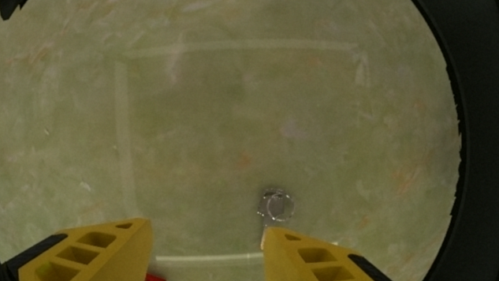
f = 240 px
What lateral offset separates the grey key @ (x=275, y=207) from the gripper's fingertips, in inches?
To line the gripper up with the grey key @ (x=275, y=207), it needs to move 1.8 in right.
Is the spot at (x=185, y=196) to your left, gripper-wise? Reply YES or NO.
YES
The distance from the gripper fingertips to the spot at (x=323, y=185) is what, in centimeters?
Right now, the spot at (x=323, y=185) is 11.8 cm from the gripper tips.
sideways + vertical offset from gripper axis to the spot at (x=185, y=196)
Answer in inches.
In the gripper's frame, pointing the fingers straight at the spot at (x=185, y=196) calls for a shift of 0.9 in left and 1.5 in down.
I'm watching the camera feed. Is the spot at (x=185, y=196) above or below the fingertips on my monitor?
The spot at (x=185, y=196) appears above the fingertips in the image.
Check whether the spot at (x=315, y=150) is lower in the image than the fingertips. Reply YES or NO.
NO.
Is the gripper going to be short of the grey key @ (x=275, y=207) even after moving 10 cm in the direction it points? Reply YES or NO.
NO
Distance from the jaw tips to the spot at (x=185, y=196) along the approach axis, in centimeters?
Depth-wise, along the approach, the spot at (x=185, y=196) lies in front of the fingers by 7.6 cm.
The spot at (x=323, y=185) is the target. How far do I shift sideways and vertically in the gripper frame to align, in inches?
The sideways and vertical offset from the gripper's axis to the spot at (x=323, y=185) is 3.3 in right and 1.1 in down.
